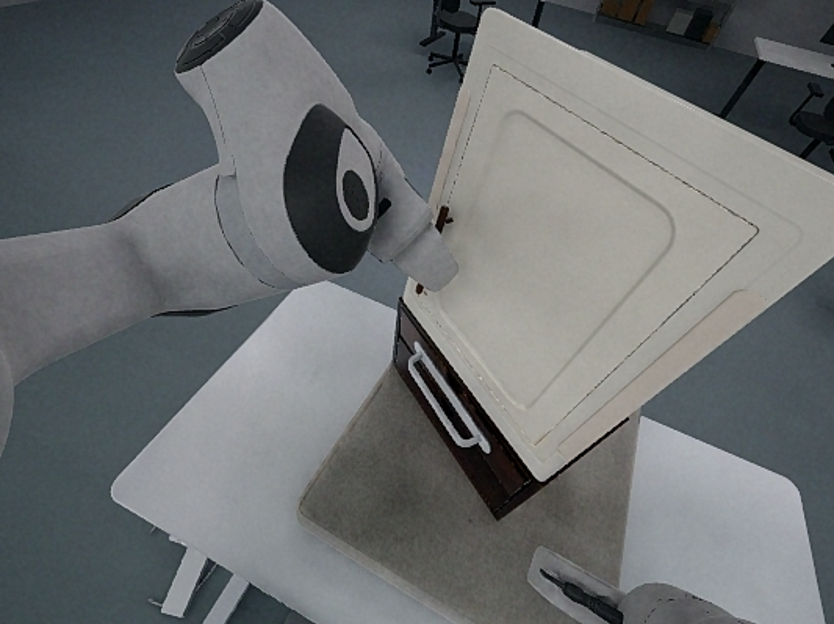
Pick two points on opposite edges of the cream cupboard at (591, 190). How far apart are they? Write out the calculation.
Real span ~ 34.6 cm
Edge pixels: (475, 40), (714, 348)
Span in pixels = sqrt((714 - 475)**2 + (348 - 40)**2) = 390 px
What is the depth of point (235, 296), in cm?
26.9
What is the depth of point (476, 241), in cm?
46.1
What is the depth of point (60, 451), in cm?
144.2
